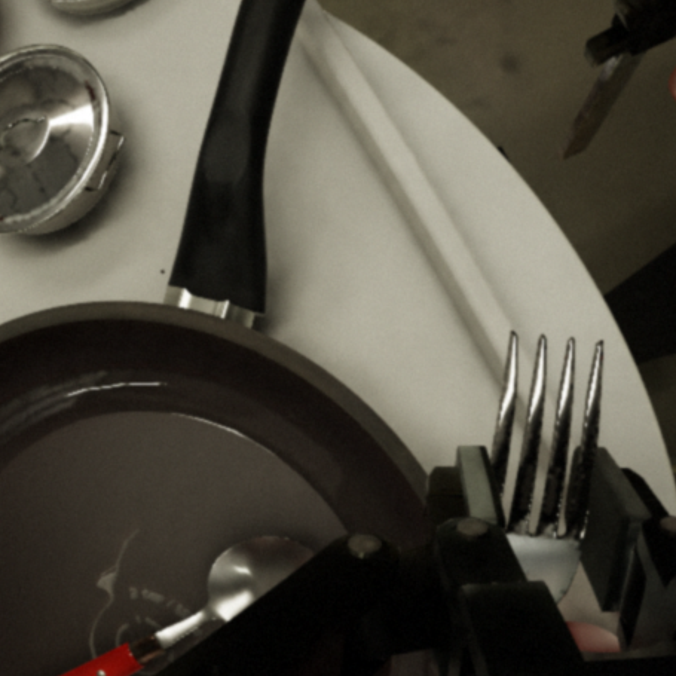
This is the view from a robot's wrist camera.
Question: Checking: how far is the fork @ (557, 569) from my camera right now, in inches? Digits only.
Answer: 6.0

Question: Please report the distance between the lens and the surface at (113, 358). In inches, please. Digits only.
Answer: 12.9

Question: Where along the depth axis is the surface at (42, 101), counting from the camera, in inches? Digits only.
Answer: 13.0

